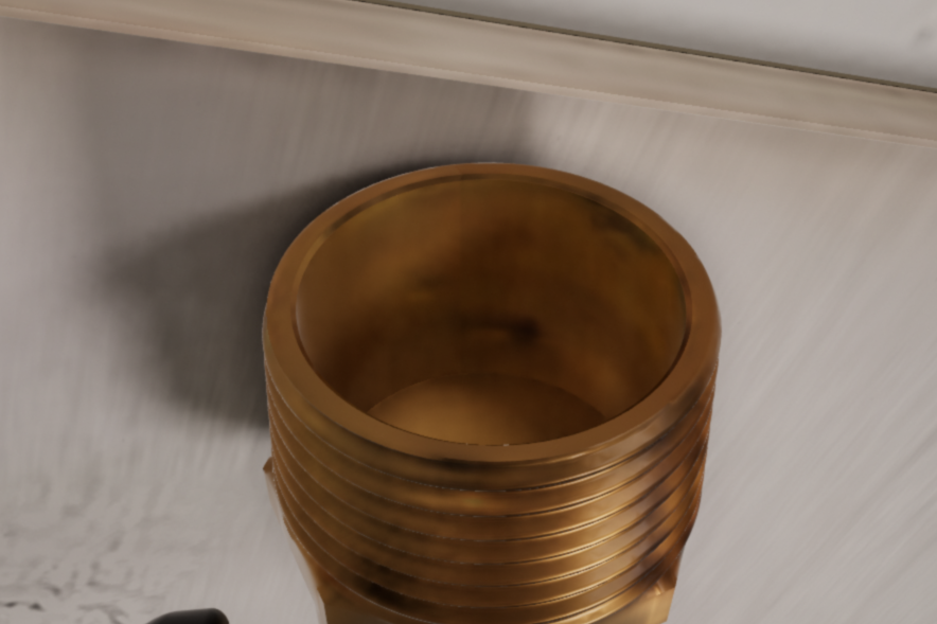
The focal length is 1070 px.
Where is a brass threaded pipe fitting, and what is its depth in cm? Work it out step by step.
Location: (428, 497)
Opposite edges: (269, 416), (710, 416)
Size in pixels = 710 - 269 = 441 px
Physical size ≈ 2.9 cm
Distance = focal length * physical size / size in pixels = 1070 * 2.9 / 441 = 7.0 cm
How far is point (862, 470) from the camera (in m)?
0.13
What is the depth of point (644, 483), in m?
0.07
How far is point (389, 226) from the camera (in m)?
0.08
